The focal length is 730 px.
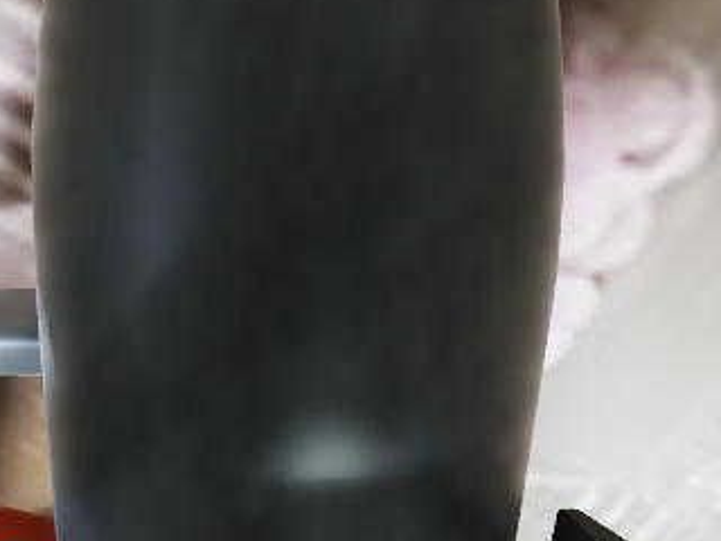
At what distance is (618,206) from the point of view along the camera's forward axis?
12.9cm

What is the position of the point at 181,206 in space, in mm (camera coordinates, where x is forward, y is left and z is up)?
(65, 16, 6)

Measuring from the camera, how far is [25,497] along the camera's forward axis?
0.540 feet

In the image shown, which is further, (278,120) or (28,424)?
(28,424)

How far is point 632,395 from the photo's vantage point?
0.469 ft

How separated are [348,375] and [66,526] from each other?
47 millimetres

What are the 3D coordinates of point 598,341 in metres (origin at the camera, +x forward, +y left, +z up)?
(0.139, -0.044, -0.013)

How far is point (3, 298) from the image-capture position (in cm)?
11.6

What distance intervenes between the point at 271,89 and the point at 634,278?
3.67 inches

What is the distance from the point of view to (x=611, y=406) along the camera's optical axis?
144 mm

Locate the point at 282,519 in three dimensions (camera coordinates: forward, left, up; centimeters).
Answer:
(7.4, 0.8, -2.5)

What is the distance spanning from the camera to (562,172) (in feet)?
0.274

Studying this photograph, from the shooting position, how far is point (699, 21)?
118 millimetres

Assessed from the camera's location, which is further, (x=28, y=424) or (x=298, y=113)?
(x=28, y=424)

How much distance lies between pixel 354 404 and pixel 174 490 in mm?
22

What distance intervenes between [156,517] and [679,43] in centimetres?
10.4

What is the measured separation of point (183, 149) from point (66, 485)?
48mm

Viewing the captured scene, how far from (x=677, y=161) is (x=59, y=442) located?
0.105 metres

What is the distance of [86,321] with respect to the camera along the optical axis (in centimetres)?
7.3

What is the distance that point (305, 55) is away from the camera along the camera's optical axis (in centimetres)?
6.1
